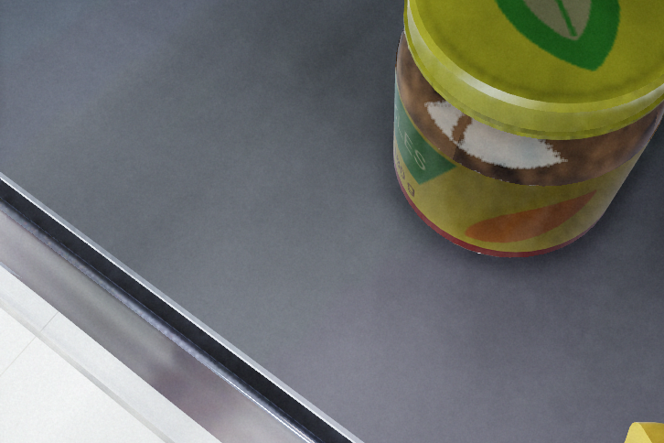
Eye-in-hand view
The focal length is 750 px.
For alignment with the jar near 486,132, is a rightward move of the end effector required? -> Yes.
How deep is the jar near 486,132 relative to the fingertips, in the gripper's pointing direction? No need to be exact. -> 8 cm.
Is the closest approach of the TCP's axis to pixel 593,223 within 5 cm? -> No.
